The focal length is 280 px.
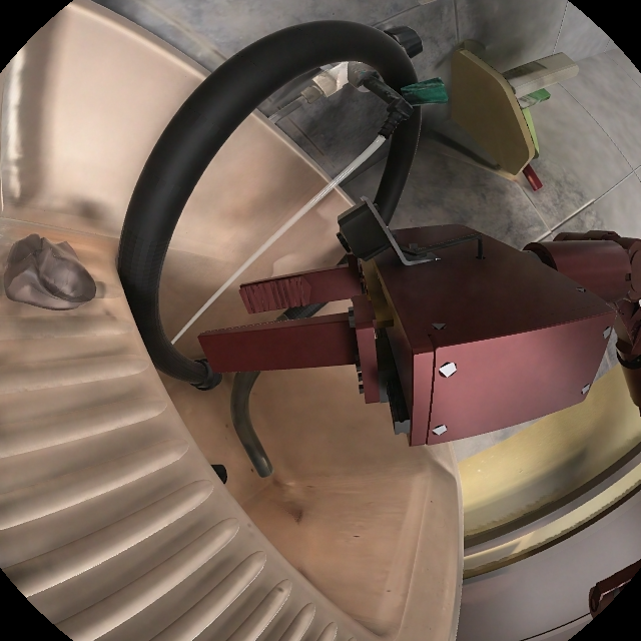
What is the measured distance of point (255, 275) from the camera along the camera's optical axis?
1.233ft

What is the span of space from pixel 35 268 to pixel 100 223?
0.309 feet

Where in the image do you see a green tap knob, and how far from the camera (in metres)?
(438, 94), 0.181 metres

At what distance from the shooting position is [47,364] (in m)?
0.083

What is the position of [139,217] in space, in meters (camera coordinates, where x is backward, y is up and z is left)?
(-0.131, 0.060, 0.105)

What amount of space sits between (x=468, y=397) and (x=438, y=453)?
424 mm

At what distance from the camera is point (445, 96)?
0.180 meters

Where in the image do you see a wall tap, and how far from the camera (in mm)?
(338,70), 211 mm

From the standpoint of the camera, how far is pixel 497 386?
73mm

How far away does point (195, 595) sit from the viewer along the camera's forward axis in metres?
0.073

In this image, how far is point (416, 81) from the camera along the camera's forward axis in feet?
0.654

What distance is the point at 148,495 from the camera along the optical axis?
3.71 inches

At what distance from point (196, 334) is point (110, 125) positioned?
0.334 meters

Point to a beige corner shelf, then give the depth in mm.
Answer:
(497, 103), 256 mm

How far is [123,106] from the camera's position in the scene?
96mm

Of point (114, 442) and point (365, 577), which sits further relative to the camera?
point (365, 577)

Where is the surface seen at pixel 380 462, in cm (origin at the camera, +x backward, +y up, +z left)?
(-42.8, -24.3, -10.2)

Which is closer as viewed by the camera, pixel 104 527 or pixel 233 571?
pixel 104 527

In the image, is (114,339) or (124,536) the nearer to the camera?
(124,536)

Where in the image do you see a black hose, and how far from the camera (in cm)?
(180, 148), 11.4 cm

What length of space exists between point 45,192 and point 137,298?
0.343ft
